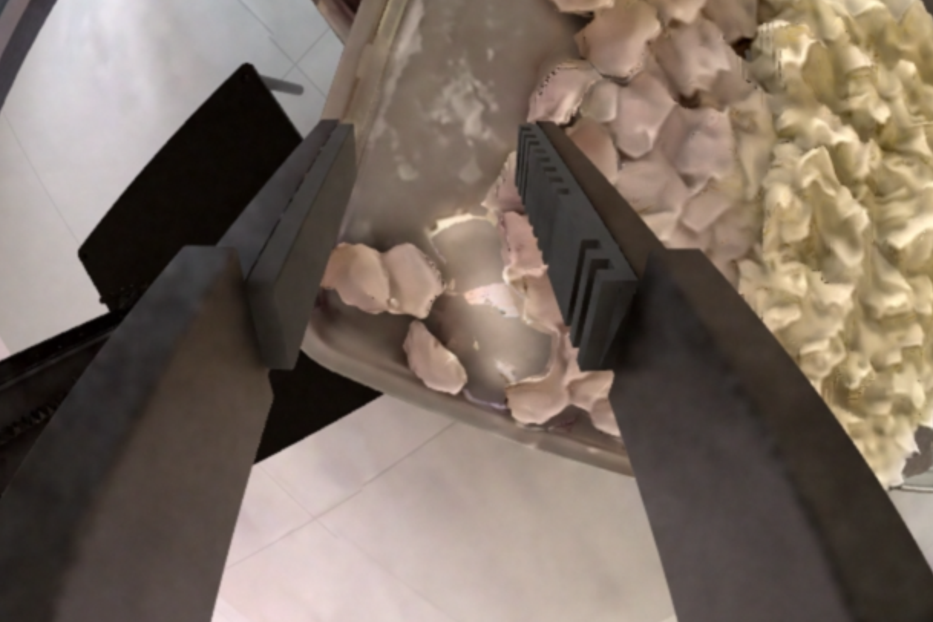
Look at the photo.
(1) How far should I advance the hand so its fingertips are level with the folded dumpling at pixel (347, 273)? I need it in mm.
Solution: 83 millimeters
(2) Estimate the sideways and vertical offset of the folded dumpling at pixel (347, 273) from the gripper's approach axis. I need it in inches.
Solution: 1.5 inches to the left / 3.2 inches down
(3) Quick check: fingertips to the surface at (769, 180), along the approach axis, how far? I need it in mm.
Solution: 68 millimeters
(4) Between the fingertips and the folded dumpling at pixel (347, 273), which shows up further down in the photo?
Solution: the folded dumpling at pixel (347, 273)
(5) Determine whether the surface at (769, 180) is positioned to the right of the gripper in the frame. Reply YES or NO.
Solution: YES
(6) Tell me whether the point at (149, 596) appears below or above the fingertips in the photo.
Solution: below
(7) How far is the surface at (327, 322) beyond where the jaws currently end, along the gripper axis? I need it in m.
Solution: 0.087 meters
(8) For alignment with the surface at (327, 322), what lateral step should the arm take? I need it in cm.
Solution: 5.0 centimeters to the left
